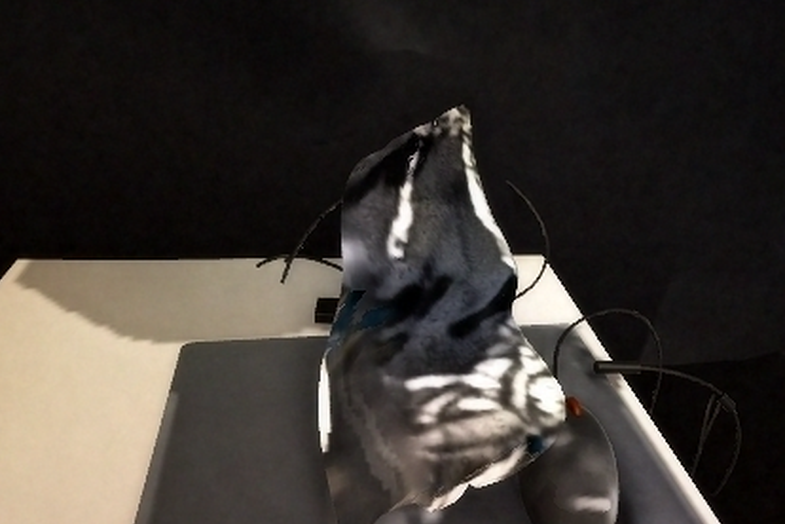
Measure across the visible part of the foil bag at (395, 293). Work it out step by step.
Physical size: about 22.4 cm
Edges: (354, 168), (462, 494)
Size in pixels = sqrt((462 - 354)^2 + (494 - 168)^2) = 343 px
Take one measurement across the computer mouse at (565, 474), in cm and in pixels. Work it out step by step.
Physical size: about 5.2 cm
Edges: (538, 456), (617, 508)
Size in pixels = sqrt((617 - 538)^2 + (508 - 456)^2) = 95 px
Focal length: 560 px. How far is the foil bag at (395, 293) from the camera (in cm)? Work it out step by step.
Depth = focal length * physical size / size in pixels = 560 * 22.4 / 343 = 36.6 cm
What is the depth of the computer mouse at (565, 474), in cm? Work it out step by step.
Depth = focal length * physical size / size in pixels = 560 * 5.2 / 95 = 30.7 cm
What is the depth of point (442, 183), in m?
0.436
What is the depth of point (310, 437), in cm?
35.3
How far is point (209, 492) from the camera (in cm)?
31.2
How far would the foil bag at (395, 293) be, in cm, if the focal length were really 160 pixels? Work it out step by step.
Depth = focal length * physical size / size in pixels = 160 * 22.4 / 343 = 10.4 cm
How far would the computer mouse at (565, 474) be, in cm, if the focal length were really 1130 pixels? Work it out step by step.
Depth = focal length * physical size / size in pixels = 1130 * 5.2 / 95 = 61.9 cm
